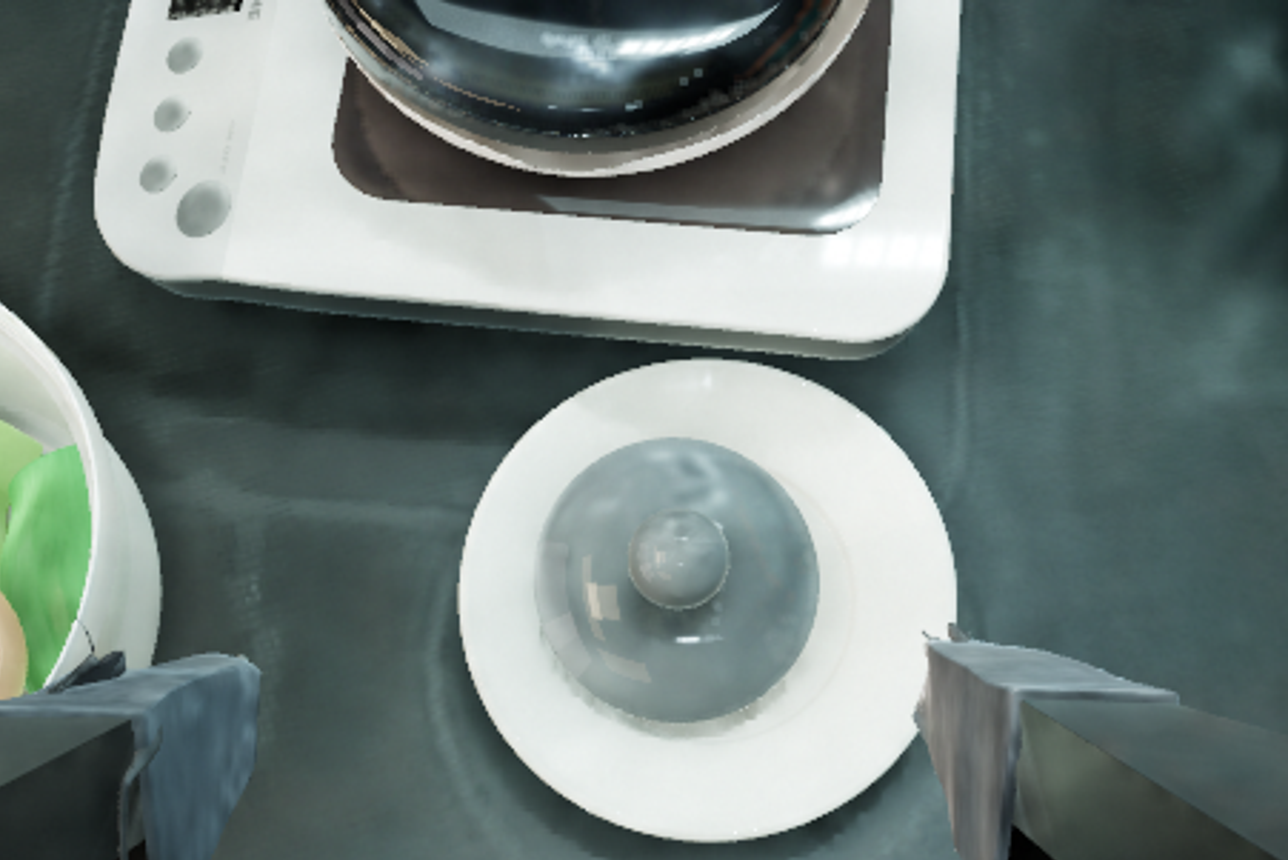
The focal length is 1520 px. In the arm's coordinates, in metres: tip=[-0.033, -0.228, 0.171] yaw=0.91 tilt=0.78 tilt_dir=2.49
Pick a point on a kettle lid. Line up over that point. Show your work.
Kettle lid: at (698, 570)
Going straight down, the gripper lands at: (629, 815)
Error right in the image ~ 0.013 m
Error up in the image ~ 0.043 m
Image right, in the arm's axes = (cos(yaw), sin(yaw)) = (cos(0.91), sin(0.91)) = (0.614, 0.790)
Image up, in the arm's axes = (-sin(yaw), cos(yaw)) = (-0.790, 0.614)
Move = error right * image right + error up * image up = 0.013 * (0.614, 0.790) + 0.043 * (-0.790, 0.614) = (-0.026, 0.037) m
New position = tip + move = (-0.033, -0.228) + (-0.026, 0.037) = (-0.059, -0.191) m
Distance to move = sqrt((-0.026)**2 + 0.037**2) = 0.045 m
Lined up to begin with (within 0.02 m)? 0.045 >= 0.02, so no
